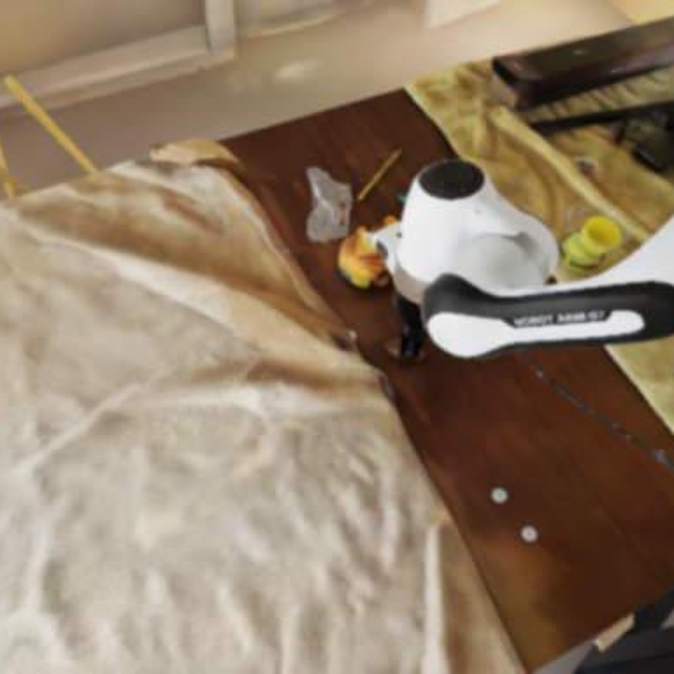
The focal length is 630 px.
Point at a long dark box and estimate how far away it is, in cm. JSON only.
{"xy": [581, 58], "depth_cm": 126.4}
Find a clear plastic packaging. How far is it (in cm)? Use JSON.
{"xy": [325, 227], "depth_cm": 106.9}
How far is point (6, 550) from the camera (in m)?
0.794
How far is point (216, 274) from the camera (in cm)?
100.3
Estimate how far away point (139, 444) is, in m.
0.874
